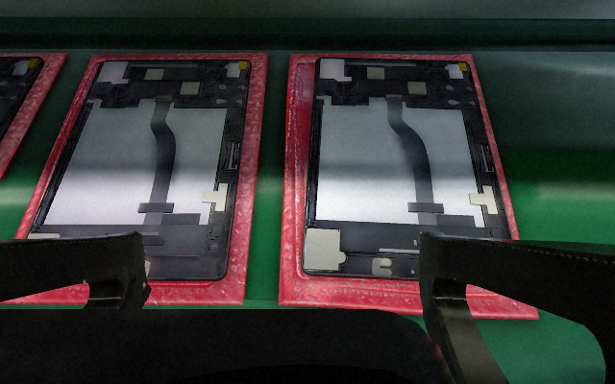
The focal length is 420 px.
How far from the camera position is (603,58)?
0.462m

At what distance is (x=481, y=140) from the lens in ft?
1.250

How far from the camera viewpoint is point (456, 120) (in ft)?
1.305

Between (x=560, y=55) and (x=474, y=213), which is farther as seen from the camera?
(x=560, y=55)

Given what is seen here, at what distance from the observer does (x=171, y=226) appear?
336mm

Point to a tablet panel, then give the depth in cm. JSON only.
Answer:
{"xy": [386, 124], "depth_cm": 39.6}

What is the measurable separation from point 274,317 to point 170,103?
42.8cm

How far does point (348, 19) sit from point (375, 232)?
0.271 metres

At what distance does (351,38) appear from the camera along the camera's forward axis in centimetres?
46.1

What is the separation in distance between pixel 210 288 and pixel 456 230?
0.642ft

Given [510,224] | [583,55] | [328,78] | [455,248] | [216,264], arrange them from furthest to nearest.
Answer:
1. [583,55]
2. [328,78]
3. [510,224]
4. [216,264]
5. [455,248]

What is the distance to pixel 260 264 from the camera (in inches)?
12.94

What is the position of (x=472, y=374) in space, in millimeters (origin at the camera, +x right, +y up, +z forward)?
(30, -33, 75)

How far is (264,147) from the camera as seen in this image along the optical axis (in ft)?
1.298

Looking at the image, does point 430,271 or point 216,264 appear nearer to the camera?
point 430,271

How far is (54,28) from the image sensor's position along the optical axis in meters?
0.470

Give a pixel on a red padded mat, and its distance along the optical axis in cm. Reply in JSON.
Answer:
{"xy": [298, 128], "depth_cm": 39.9}

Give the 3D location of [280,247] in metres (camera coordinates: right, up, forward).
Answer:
(-0.022, -0.045, 0.337)

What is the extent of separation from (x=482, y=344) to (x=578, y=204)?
0.342 m
